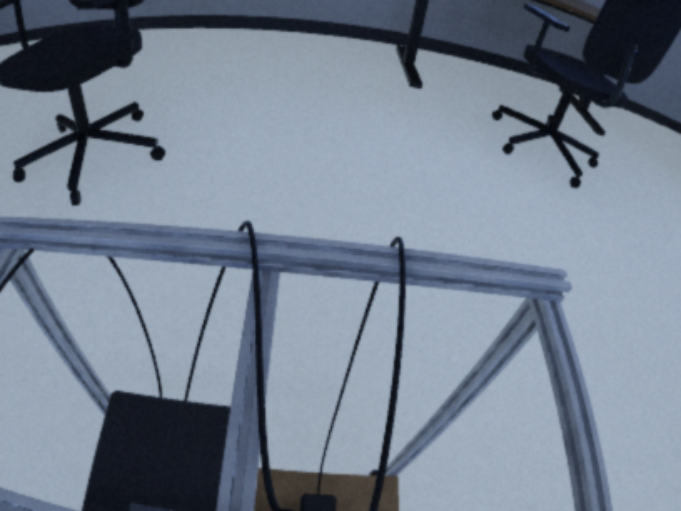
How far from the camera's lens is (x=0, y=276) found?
11.30 inches

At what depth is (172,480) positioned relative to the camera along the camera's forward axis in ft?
1.302

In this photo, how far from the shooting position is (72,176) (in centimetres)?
127.8

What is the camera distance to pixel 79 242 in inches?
11.44

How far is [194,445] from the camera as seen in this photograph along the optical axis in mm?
430

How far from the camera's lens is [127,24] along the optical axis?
108.2 centimetres

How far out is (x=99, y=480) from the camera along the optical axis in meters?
0.376

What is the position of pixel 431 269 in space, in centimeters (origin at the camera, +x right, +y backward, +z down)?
(6.7, -31.5, 1.0)

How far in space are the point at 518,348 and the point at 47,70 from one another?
4.643 ft

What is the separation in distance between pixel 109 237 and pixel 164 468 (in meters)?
0.272

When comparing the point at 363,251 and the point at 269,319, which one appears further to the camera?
the point at 363,251

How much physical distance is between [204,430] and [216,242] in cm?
25.9

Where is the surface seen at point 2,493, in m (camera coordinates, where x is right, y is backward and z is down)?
(-0.179, -0.155, 0.125)

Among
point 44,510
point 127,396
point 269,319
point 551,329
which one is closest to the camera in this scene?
point 44,510

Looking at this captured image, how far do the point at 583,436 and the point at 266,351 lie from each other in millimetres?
233

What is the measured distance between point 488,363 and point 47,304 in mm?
465

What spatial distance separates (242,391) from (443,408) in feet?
1.178

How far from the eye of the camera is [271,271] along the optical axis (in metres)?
0.317

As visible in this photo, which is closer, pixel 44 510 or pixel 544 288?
pixel 44 510

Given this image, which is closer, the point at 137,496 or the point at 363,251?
the point at 363,251

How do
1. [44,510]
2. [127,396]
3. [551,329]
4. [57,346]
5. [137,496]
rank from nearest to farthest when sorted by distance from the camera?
[44,510] → [551,329] → [137,496] → [57,346] → [127,396]

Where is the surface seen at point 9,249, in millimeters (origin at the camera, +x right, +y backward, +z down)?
(-283, -296, -11)

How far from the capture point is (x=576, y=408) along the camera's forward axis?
0.273 m
